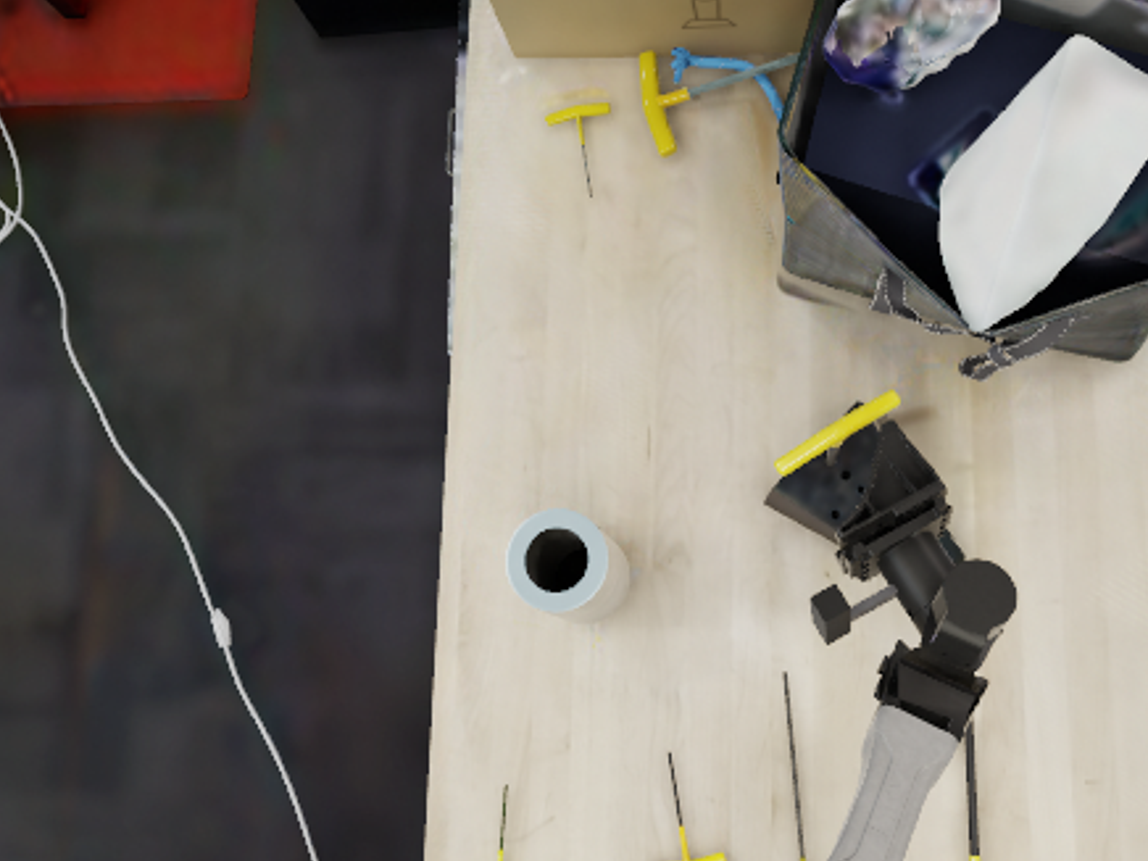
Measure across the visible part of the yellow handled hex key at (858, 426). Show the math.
Actual size ≈ 12.6 cm
Edges: (784, 476), (900, 399)
Size in the image = √((900 − 784)² + (476 − 399)²) = 139 px
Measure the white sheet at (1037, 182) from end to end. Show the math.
Actual size ≈ 23.4 cm
Edges: (950, 280), (1139, 71)
Size in the image = √((1139 − 950)² + (280 − 71)²) = 282 px
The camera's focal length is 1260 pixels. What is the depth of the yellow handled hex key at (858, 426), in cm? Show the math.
Distance from the camera = focal length × actual size ÷ size in the image = 1260 × 12.6 ÷ 139 = 114.2 cm
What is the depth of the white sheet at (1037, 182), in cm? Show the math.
Distance from the camera = focal length × actual size ÷ size in the image = 1260 × 23.4 ÷ 282 = 104.6 cm
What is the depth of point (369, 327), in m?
2.415
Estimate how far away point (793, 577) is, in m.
1.329
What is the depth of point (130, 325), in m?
2.491
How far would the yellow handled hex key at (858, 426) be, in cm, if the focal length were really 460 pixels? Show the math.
Distance from the camera = focal length × actual size ÷ size in the image = 460 × 12.6 ÷ 139 = 41.7 cm
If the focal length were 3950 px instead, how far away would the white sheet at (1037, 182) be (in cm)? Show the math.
Distance from the camera = focal length × actual size ÷ size in the image = 3950 × 23.4 ÷ 282 = 327.8 cm
